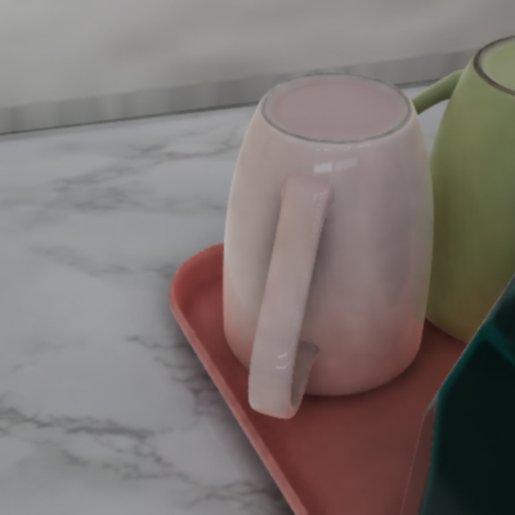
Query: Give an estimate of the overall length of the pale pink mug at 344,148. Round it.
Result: It measures roughly 0.12 m.
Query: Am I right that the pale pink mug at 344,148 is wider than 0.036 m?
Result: Yes
